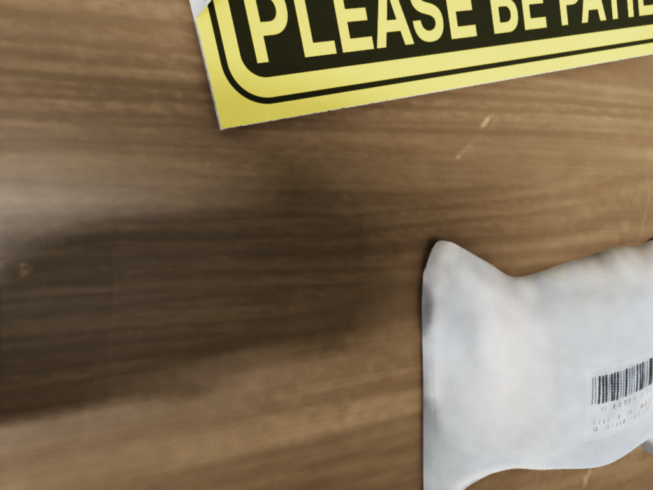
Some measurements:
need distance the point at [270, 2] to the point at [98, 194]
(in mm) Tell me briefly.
~78 mm
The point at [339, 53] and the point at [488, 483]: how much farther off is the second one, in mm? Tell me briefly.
Roughly 50 mm farther from the camera.
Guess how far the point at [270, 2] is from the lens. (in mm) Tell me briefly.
145 mm, roughly.
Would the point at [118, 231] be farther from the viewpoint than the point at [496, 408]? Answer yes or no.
no
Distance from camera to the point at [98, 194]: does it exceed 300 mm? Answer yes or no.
no
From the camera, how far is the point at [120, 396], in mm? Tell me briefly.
Roughly 141 mm from the viewpoint.
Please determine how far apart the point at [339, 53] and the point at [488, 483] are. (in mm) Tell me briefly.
188 mm
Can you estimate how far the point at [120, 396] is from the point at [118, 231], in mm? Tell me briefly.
It comes to 49 mm.
